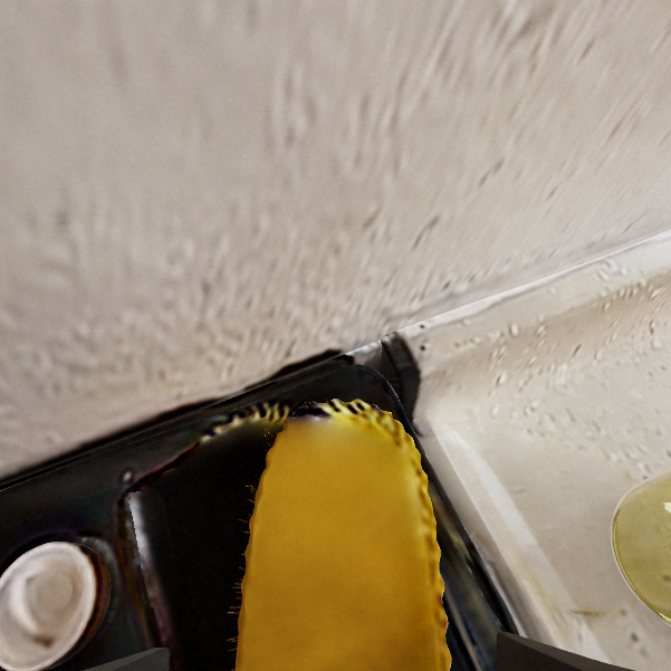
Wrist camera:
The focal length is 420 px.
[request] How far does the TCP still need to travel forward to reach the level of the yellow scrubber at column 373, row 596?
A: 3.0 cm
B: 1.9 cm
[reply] B
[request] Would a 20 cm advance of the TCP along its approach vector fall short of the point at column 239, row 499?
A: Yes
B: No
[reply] B
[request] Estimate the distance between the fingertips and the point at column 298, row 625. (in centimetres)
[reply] 2.0 cm
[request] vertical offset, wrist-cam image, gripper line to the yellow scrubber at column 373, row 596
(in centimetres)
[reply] up 0.7 cm
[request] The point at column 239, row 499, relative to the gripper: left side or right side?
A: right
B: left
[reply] B
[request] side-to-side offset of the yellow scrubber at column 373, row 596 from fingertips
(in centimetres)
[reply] right 1.0 cm
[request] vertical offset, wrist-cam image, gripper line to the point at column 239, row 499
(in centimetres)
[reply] up 1.9 cm
